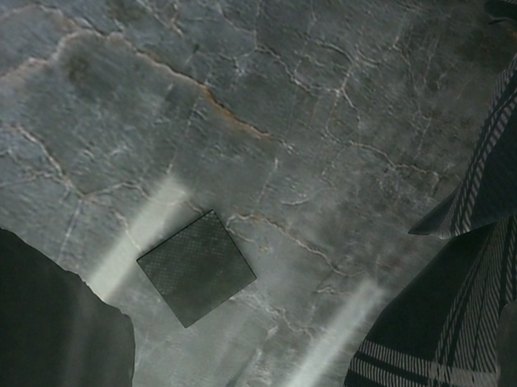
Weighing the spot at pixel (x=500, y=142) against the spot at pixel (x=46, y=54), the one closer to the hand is the spot at pixel (x=500, y=142).
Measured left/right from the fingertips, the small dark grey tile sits 1.6 inches left.
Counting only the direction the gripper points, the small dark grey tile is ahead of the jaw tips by 6.2 inches.
